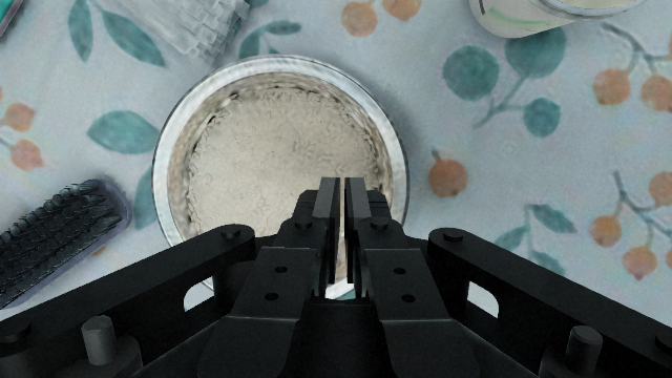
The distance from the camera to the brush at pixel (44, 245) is 24.2 centimeters.
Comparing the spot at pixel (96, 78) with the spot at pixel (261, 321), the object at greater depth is the spot at pixel (96, 78).
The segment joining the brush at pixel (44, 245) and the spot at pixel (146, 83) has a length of 10.7 centimeters.
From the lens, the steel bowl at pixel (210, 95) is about 22.2 centimeters away.
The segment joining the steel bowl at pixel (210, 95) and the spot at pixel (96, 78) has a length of 8.9 centimeters.
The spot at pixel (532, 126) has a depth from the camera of 25.6 centimeters.
